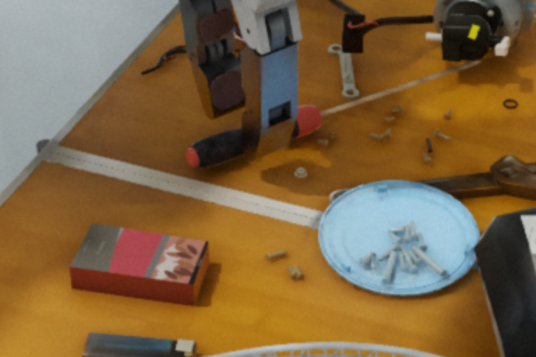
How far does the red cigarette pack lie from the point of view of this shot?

1011 mm

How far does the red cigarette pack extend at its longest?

97 mm

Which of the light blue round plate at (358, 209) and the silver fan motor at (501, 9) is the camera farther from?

the silver fan motor

